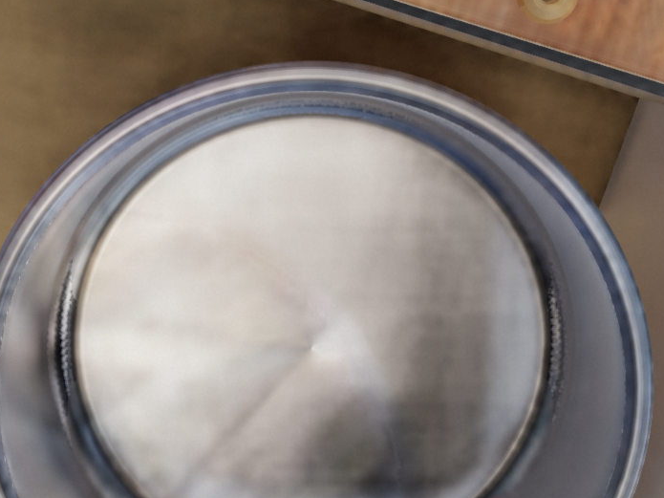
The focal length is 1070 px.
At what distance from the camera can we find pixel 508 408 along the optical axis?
0.182 metres

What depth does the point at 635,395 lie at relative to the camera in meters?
0.152

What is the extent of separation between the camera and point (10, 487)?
0.502 feet

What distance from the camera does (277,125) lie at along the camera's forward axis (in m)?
0.171

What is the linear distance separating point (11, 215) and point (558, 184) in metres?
0.125

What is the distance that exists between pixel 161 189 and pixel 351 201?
3.1 centimetres

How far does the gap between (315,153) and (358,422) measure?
4.7cm

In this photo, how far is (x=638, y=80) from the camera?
0.143 meters

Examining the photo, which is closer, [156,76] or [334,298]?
[334,298]

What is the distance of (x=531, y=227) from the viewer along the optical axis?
0.571 ft

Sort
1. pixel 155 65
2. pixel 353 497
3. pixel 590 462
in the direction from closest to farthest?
pixel 590 462, pixel 353 497, pixel 155 65

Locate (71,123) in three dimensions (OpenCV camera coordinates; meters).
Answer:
(-0.054, -0.026, 0.219)

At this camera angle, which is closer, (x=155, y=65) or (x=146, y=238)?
(x=146, y=238)

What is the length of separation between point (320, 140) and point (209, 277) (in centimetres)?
2.9

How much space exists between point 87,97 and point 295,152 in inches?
2.56

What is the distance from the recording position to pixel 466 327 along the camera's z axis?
0.588ft

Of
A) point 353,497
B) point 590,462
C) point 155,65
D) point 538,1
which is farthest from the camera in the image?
point 155,65

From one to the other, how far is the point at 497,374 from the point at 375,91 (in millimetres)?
61

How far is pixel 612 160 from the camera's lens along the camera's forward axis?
0.729 feet

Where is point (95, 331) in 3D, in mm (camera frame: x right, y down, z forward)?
(-40, 14, 177)

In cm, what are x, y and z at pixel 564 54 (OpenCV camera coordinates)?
(3.1, -2.6, 14.2)

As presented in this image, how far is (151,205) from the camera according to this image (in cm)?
17.3
